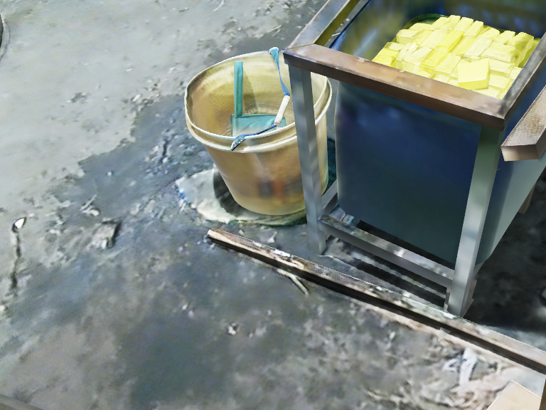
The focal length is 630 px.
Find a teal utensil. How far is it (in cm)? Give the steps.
Pixel: (237, 86)
Edge pixels: (238, 60), (238, 100)
Apparent size = 100 − 60 = 40 px
Actual size ≈ 7.9 cm
Distance = focal length × actual size ÷ apparent size = 630 × 7.9 ÷ 40 = 124.4 cm
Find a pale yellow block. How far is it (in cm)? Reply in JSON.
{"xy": [421, 53], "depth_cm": 98.3}
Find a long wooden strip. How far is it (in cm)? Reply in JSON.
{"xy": [308, 269], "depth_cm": 117.7}
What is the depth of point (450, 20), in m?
1.015
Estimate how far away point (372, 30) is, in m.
0.972
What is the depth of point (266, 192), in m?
1.250
